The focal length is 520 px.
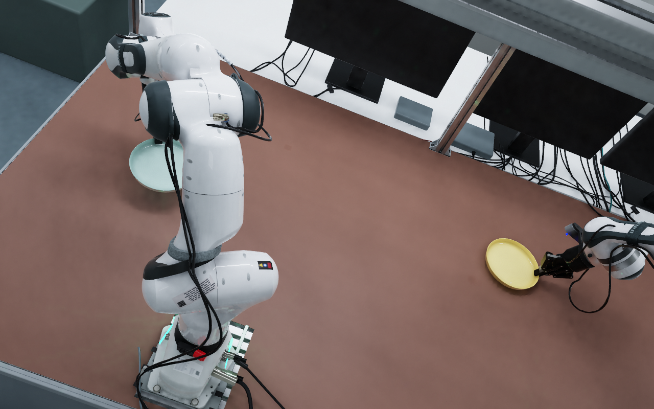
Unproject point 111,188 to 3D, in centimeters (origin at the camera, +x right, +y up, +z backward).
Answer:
(-60.5, 4.5, -145.8)

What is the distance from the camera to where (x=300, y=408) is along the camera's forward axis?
1247 mm

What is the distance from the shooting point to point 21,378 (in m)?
1.13

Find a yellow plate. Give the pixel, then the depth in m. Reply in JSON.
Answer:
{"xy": [517, 264], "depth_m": 1.681}

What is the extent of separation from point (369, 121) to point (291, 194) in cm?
47.9

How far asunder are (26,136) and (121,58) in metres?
1.52

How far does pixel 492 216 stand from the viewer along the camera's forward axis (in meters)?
1.79

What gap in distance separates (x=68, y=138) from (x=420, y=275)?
1.11 metres

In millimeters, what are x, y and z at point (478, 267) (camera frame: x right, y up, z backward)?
(480, -198, -1647)

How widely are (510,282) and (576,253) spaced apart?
0.691 ft

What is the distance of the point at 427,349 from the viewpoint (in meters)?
1.43

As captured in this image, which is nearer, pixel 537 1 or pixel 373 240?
pixel 537 1

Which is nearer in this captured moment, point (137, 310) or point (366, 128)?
point (137, 310)

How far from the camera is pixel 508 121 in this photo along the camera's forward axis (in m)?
1.90

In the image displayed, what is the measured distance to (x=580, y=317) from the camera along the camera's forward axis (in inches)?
64.57

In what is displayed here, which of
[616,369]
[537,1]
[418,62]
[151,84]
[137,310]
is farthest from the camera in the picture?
[418,62]

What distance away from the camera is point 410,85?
1.89m

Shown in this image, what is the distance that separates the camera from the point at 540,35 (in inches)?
12.34
